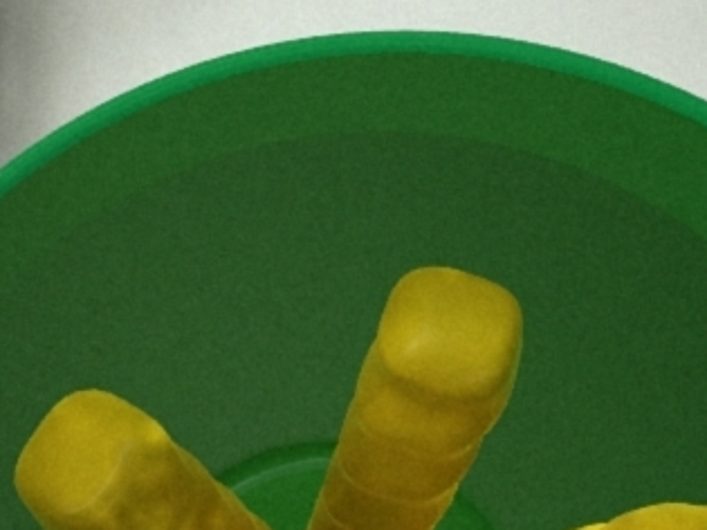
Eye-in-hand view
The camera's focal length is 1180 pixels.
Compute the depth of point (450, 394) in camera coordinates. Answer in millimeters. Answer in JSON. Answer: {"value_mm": 97}
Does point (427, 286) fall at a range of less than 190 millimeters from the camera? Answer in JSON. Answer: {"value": true}
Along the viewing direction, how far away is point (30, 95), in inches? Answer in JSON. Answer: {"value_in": 10.8}
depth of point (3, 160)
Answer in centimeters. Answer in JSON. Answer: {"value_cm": 26.8}
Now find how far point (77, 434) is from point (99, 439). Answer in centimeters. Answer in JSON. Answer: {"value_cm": 0.2}
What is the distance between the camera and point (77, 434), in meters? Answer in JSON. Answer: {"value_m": 0.093}
